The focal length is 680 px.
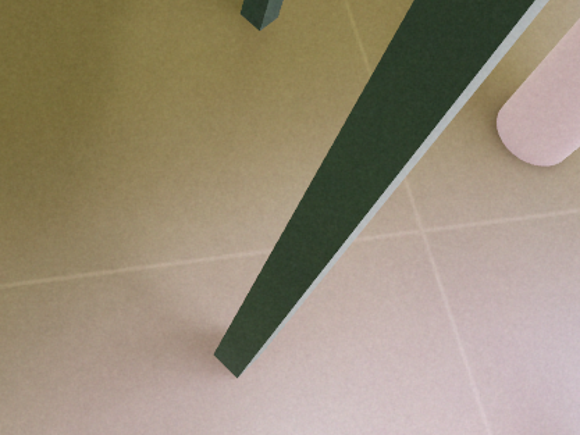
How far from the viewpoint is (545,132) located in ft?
3.42

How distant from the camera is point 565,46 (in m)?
0.97

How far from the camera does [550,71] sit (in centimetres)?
99.9

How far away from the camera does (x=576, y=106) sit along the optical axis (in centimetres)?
98.5

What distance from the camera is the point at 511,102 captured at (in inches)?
43.05

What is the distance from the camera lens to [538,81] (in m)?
1.02

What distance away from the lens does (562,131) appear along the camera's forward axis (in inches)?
40.48

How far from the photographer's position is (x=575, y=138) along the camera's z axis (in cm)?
103.9

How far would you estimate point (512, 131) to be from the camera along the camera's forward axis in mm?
1084
